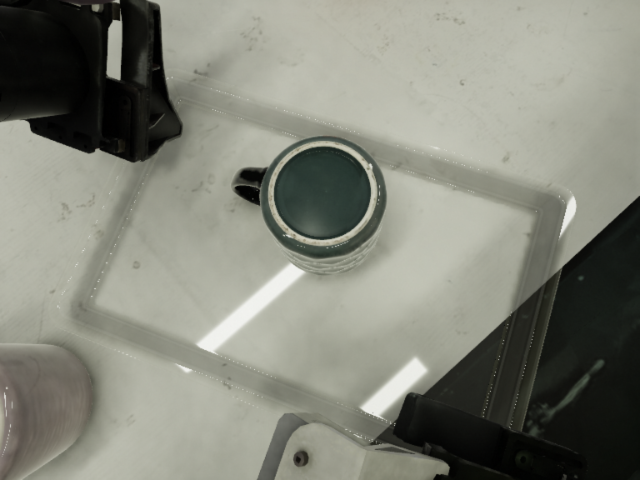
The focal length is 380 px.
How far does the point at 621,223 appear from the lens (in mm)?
326

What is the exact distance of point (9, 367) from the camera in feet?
0.817

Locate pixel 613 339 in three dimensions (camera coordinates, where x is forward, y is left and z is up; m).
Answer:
(0.307, -0.235, -0.080)

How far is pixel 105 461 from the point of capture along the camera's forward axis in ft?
1.016

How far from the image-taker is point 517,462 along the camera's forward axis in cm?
18.8

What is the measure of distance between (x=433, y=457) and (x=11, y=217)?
0.400 meters

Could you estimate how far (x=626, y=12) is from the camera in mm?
363

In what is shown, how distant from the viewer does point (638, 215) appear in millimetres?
327

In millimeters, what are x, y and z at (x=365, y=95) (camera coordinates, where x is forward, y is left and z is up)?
(360, -43, 135)

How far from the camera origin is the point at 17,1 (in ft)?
0.680

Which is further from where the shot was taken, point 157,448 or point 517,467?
point 157,448

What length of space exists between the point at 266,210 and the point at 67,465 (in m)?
0.271

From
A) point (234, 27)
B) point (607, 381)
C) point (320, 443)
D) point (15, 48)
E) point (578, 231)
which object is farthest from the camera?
point (234, 27)

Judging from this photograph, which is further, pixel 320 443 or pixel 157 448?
pixel 157 448

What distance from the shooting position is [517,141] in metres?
0.344

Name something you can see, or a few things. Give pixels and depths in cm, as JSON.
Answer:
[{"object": "grey-green mug", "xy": [318, 235], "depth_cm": 24.5}]

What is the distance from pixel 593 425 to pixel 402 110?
30.1 cm

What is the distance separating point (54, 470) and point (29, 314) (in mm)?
130
